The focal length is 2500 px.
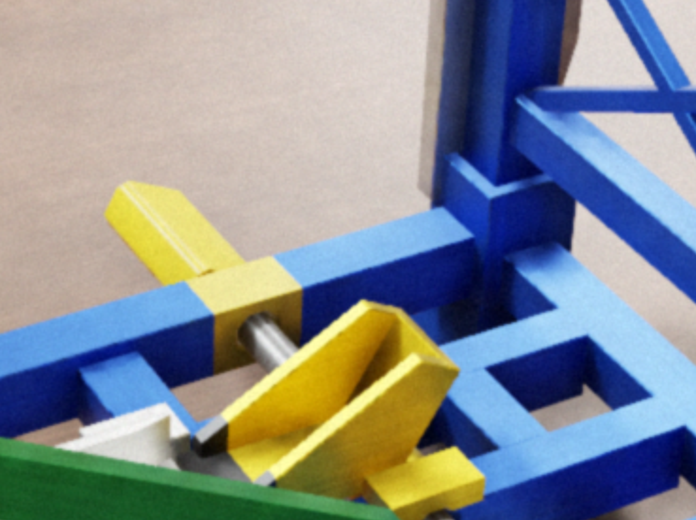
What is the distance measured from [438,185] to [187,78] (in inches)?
4.48

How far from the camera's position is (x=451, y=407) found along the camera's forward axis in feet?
1.422

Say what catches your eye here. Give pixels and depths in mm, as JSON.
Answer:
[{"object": "pin", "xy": [146, 213], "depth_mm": 472}]

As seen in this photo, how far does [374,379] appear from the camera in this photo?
0.418 metres

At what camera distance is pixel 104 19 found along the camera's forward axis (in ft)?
1.943

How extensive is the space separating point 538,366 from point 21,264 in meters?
0.118

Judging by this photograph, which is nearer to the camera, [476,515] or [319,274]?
[476,515]

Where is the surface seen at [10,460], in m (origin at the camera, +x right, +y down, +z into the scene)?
(-0.044, 0.026, 0.323)

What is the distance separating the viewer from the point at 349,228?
0.523m

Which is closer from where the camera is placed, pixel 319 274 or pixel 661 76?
pixel 661 76

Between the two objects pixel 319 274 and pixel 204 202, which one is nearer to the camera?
pixel 319 274

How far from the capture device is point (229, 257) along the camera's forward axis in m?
0.467

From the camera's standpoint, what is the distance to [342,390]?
0.420 metres

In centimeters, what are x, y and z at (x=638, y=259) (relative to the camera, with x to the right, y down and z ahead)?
(6.0, 0.0, 51.8)

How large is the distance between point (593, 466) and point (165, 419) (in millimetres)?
73

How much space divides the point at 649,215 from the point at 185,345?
0.086 metres

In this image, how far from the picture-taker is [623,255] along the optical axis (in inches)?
20.45

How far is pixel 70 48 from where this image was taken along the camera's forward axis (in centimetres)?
58.1
